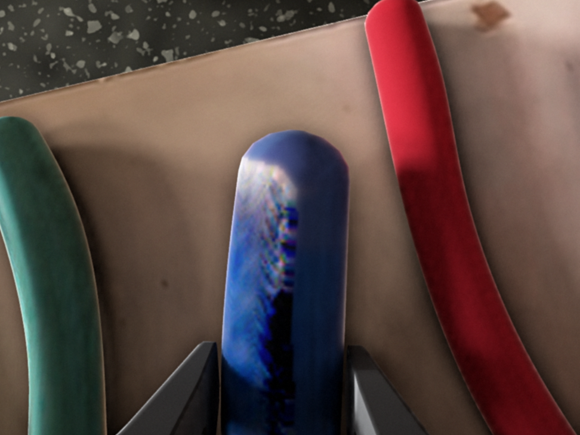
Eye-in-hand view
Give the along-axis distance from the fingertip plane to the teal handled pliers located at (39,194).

~1.5 centimetres

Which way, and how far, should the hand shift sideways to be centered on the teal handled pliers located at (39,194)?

Left 5.1 centimetres

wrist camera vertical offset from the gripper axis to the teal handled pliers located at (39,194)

Up 3.0 centimetres

